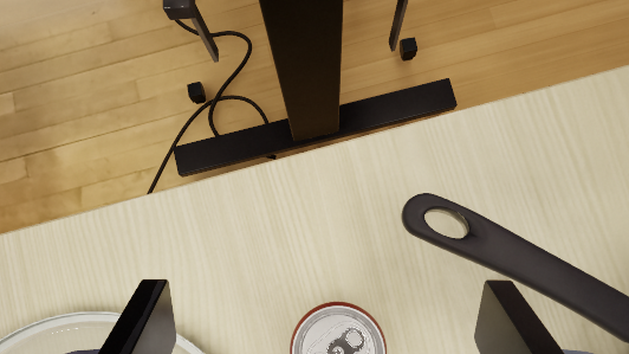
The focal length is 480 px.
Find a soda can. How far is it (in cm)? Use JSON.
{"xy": [345, 340], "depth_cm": 27.6}
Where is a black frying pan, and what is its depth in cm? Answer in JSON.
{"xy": [627, 313], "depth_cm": 29.4}
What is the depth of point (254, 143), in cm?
104.6
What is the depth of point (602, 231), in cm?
37.7
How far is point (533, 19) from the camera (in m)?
1.147
